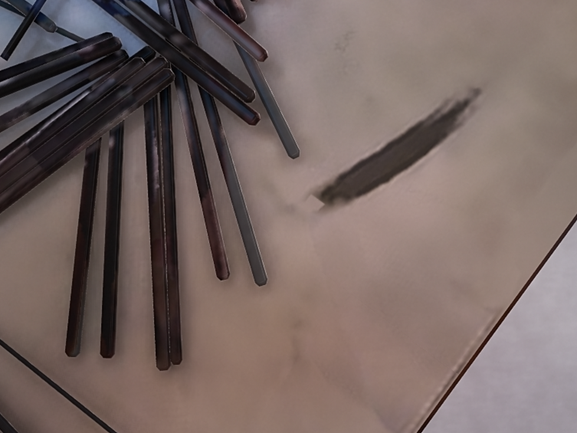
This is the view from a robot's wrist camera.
Prompt: Find the real distance, not the image one, between the point at (170, 180) and the dark reddish-brown rod located at (162, 319).
[A] 4.2 cm
[B] 2.3 cm
Response: [A] 4.2 cm

Prompt: Find the distance between the point at (2, 181) and the camera.
[A] 75.9 cm
[B] 26.0 cm
[C] 129.7 cm
[D] 44.4 cm
Response: [B] 26.0 cm

Prompt: What depth would a depth sensor at the camera report for the dark reddish-brown rod located at (162, 319)?
[A] 24.8 cm
[B] 13.2 cm
Response: [A] 24.8 cm

Prompt: What's the as-the-crow-flies distance from the point at (211, 123) to the point at (2, 181)?
[A] 13.6 cm
[B] 6.7 cm
Response: [B] 6.7 cm

